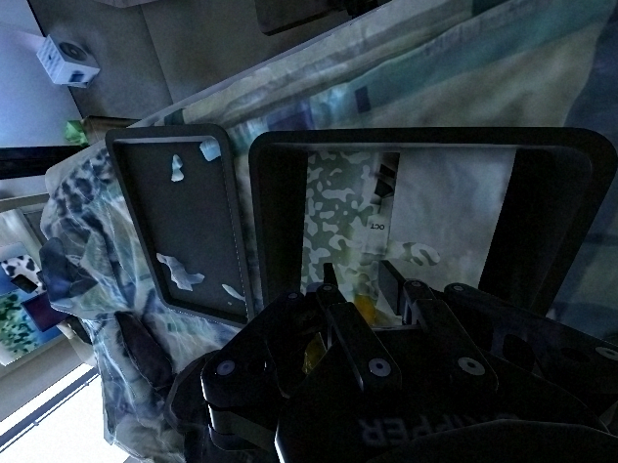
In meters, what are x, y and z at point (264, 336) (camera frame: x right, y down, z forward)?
(-0.017, 0.040, 0.086)

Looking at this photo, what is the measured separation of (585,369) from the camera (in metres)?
0.066

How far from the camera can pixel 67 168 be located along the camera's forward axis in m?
0.571

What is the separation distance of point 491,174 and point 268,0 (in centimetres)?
51.5

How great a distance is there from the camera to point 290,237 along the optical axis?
294 millimetres

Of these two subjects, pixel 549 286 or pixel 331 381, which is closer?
pixel 331 381

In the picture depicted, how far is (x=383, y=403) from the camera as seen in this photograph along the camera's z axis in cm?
6.1

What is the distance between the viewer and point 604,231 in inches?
8.36

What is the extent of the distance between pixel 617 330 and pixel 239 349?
0.374 m

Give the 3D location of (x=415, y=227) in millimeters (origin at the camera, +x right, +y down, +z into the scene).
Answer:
(99, -4, 210)

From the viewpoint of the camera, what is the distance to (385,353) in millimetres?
68

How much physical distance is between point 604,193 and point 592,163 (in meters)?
0.020

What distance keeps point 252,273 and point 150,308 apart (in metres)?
0.393

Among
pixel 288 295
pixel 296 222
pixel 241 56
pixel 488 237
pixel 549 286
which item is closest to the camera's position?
pixel 288 295

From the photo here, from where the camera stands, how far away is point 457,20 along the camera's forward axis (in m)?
0.194

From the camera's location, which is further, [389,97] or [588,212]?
[389,97]

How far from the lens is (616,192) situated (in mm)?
200
